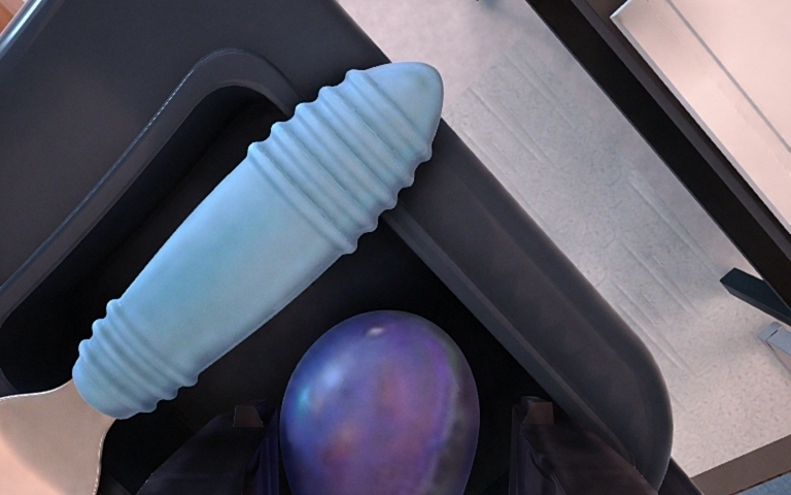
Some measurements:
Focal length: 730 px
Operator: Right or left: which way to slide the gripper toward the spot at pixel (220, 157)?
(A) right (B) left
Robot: B
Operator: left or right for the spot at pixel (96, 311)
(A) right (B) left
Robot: B
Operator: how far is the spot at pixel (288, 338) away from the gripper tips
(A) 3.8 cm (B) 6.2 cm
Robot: A
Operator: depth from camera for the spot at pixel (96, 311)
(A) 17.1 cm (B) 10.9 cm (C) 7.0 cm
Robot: A
